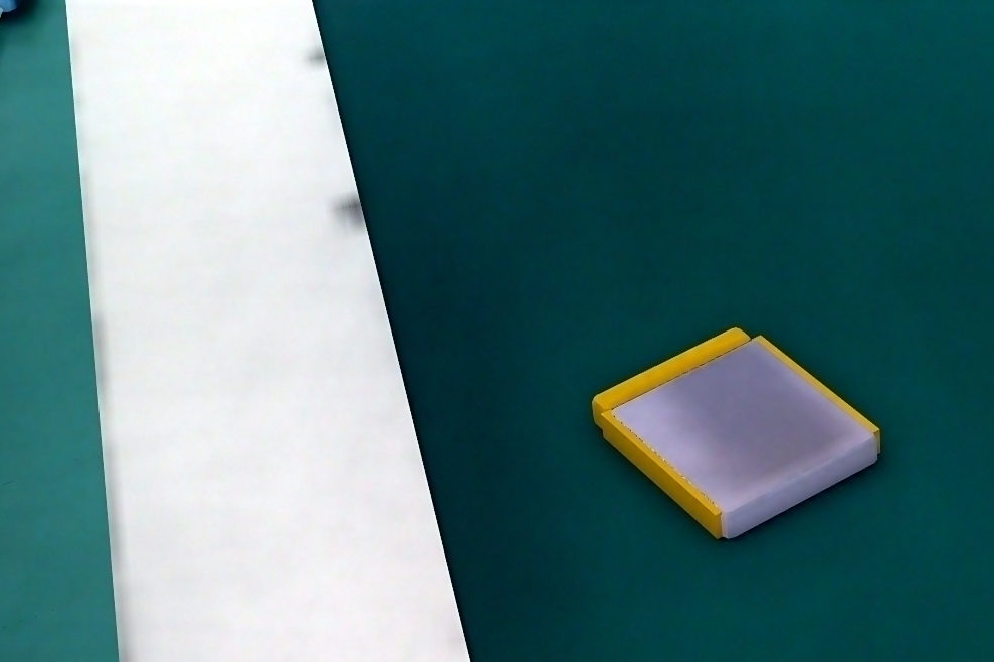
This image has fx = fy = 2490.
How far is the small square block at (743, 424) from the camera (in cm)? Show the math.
Actual size ≈ 2.4 cm
Edges: (647, 476), (821, 383)
Size in pixels = √((821 - 647)² + (476 - 383)²) = 197 px
Distance = focal length · actual size / size in pixels = 2490 · 2.4 / 197 = 30.3 cm
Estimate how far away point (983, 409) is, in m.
0.294
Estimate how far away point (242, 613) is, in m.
0.273
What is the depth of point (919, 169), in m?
0.334
